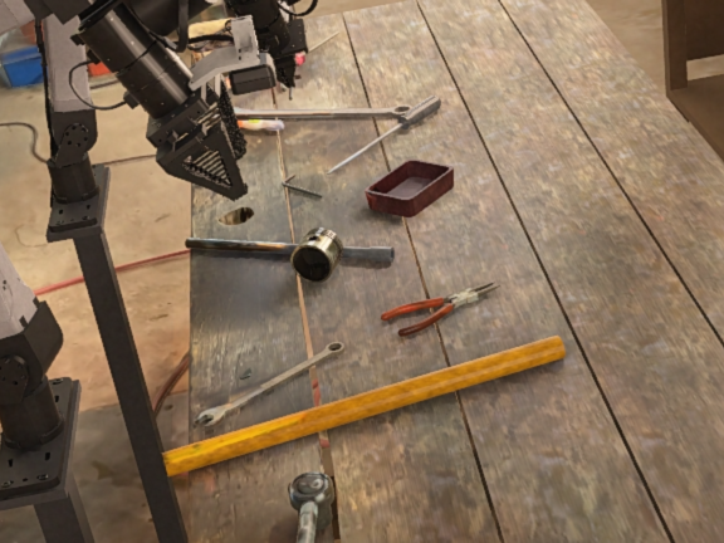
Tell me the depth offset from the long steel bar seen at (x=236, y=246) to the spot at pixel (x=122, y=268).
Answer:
approx. 1.77 m
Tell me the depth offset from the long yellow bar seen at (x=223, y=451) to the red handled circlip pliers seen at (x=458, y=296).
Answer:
approx. 0.22 m
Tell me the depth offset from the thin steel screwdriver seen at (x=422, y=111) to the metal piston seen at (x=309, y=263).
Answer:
approx. -0.36 m
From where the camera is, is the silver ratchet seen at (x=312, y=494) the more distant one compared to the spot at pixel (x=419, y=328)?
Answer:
no
